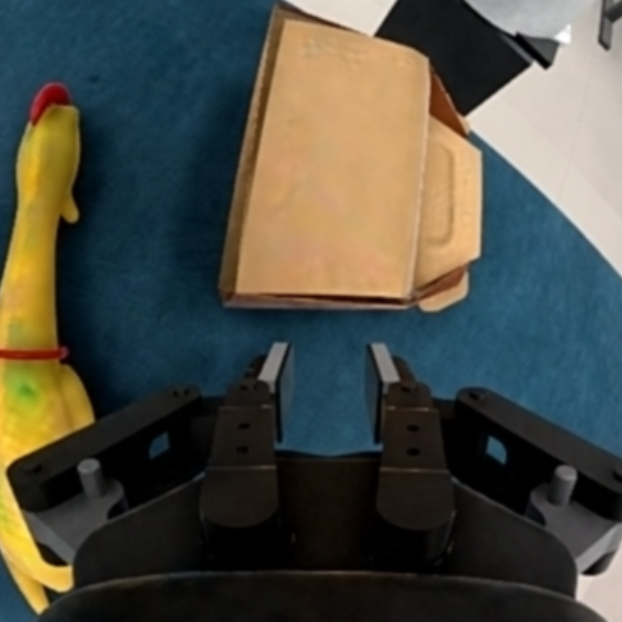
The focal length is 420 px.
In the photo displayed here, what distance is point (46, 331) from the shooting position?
0.565ft

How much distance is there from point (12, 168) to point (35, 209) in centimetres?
5.9

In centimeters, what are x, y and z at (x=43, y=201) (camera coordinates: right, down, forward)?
(-13.3, -5.1, 17.5)

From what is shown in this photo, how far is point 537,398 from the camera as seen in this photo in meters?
0.28

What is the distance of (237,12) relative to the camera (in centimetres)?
23.6

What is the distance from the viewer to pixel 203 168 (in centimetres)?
22.7

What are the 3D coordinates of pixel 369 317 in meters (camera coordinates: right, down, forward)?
(0.035, 0.004, 0.249)

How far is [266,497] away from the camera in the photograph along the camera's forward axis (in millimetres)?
60

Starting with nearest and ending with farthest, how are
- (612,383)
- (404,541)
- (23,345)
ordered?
(404,541) → (23,345) → (612,383)

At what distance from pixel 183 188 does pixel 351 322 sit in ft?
0.41

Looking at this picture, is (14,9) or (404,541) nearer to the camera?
(404,541)

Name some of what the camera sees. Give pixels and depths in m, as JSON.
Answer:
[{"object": "brown cardboard box", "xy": [340, 180], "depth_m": 0.156}, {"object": "yellow rubber chicken", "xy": [17, 354], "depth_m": 0.153}]

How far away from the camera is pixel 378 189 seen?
6.31 inches

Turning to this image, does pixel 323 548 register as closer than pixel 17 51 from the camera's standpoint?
Yes

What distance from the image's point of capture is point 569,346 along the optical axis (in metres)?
0.29

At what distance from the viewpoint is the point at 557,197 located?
4.005 feet

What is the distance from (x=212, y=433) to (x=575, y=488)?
0.09 m

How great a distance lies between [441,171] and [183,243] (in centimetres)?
14.8
